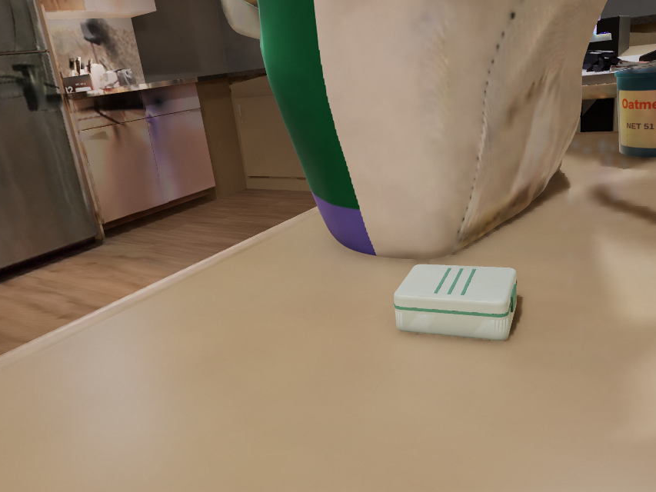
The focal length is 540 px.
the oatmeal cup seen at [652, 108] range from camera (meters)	0.501
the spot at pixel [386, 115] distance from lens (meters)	0.313
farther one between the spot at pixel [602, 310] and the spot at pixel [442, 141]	spot at pixel [442, 141]
